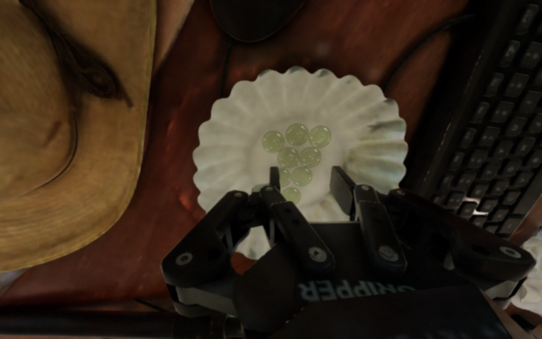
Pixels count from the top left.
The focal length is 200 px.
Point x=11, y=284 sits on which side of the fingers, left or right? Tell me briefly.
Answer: Pretty sure it's left.
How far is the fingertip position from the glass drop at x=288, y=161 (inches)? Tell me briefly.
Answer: approx 0.7 inches
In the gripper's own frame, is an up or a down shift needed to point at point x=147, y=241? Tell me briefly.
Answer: Shift down.
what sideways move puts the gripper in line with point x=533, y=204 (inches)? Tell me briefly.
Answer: 9.1 inches right, approximately.
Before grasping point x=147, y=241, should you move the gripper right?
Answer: Nope.
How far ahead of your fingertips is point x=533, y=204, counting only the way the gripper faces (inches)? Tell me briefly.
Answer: Roughly 0.4 inches.
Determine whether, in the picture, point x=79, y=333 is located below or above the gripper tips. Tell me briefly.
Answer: In the picture, point x=79, y=333 is below the gripper tips.
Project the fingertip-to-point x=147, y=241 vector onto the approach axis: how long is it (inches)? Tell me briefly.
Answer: That'd be 0.7 inches.
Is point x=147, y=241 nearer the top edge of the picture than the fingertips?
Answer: Nope.
